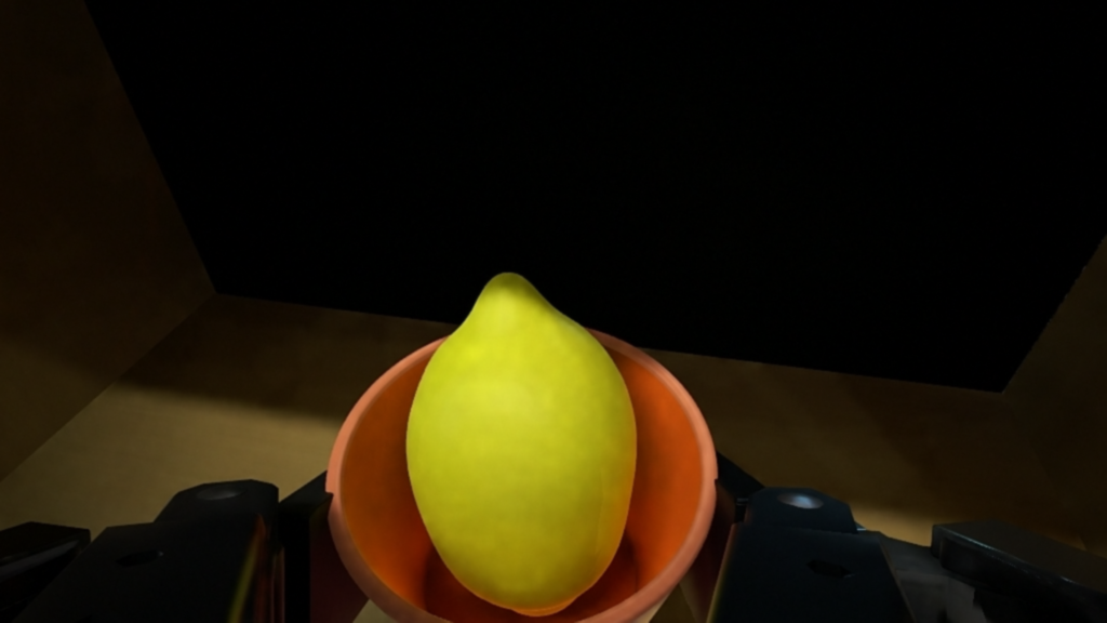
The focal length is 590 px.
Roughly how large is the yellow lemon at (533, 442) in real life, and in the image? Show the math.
Real span ≈ 4.1 cm
Endpoints: (443, 562), (605, 349)
Span in pixels = √((605 − 443)² + (562 − 349)²) = 268 px
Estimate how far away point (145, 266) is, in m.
0.22
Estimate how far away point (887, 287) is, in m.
0.18
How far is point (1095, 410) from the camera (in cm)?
15.7
